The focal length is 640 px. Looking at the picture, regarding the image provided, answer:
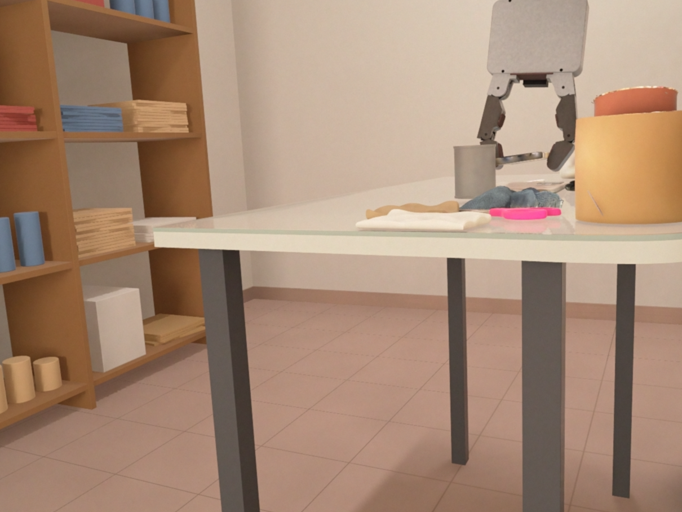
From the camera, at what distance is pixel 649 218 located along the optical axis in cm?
60.5

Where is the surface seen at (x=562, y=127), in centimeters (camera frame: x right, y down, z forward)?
(36.8, -21.4, 105.9)

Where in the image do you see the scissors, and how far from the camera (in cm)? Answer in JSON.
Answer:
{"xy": [522, 215], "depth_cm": 68.0}

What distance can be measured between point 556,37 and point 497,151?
0.205m

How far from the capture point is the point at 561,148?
1.062 metres

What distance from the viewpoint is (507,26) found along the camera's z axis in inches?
43.04

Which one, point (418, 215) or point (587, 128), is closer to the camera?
point (587, 128)

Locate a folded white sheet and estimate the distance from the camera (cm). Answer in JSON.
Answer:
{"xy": [406, 223], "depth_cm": 65.8}

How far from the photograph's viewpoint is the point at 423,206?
31.17 inches

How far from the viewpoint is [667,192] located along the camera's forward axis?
1.967ft

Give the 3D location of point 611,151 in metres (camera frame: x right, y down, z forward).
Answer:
(0.259, -0.099, 0.609)

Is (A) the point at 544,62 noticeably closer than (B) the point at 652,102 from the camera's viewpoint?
No

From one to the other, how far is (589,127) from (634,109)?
43 mm

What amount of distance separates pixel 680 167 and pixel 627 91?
8.8cm

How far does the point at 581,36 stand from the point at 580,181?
1.656 ft

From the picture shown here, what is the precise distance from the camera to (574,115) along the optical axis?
1.051 m

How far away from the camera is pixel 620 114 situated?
2.037ft

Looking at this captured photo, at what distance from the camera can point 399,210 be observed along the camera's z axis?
0.730m

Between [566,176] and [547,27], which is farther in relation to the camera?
[566,176]

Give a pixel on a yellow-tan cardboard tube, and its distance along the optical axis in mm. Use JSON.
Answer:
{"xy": [625, 185], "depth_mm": 607}
